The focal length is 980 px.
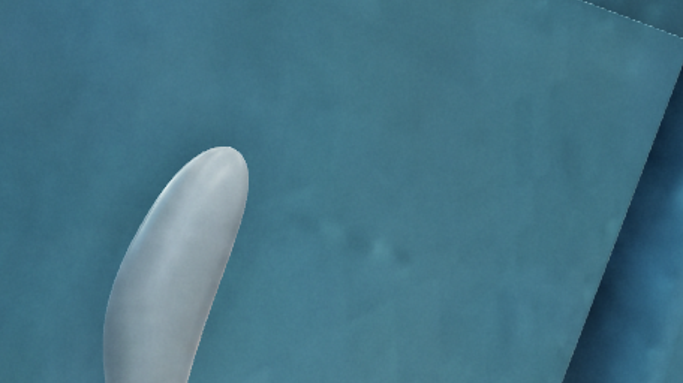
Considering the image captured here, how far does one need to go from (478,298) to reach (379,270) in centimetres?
2.6

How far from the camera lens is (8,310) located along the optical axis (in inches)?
5.46

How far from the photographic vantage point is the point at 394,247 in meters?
0.174

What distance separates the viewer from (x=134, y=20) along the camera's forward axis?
13.5 centimetres

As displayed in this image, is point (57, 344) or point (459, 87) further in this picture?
point (459, 87)

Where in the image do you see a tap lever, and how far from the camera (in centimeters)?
(184, 268), 10.7 centimeters

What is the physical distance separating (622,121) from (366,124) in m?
0.062

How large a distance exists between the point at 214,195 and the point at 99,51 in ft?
0.123

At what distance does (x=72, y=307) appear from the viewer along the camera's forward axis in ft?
0.472

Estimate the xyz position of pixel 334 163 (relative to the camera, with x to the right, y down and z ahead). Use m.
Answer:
(-0.001, -0.005, 0.161)

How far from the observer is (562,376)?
8.25 inches

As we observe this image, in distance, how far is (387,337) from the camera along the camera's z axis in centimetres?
17.9

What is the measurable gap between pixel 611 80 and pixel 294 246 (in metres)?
0.074

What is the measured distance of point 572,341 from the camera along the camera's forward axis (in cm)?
20.8

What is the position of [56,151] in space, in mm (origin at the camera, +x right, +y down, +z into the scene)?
(-39, -6, 135)

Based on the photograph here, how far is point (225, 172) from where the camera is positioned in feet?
0.361
